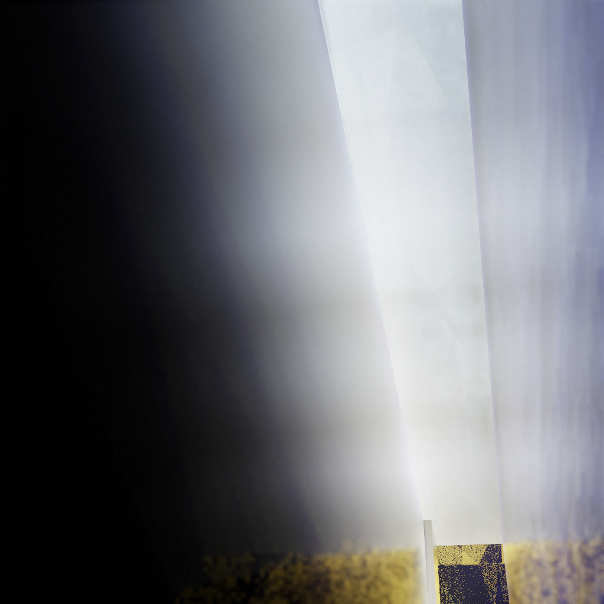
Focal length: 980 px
Question: Tell me the distance between the surface at (308, 17) and the surface at (164, 95). I need it in cm. Just the number.
Answer: 43.7

Question: How much more depth does the surface at (436, 226) have than the surface at (56, 341) (cm)? Just the number.
Answer: 79.4

Question: Nearer to camera: the surface at (59, 578), or the surface at (308, 17)?
Answer: surface at (59, 578)

Question: Need depth of the surface at (164, 95) from the camera. I need it in cm. Just the number.
Answer: 33.6

Question: Say the depth of the surface at (465, 470). I need it in cm. Just the number.
Answer: 140.3

Question: How far into the scene is the surface at (400, 168), counting from the camera (cm)? Just the number.
Answer: 96.1

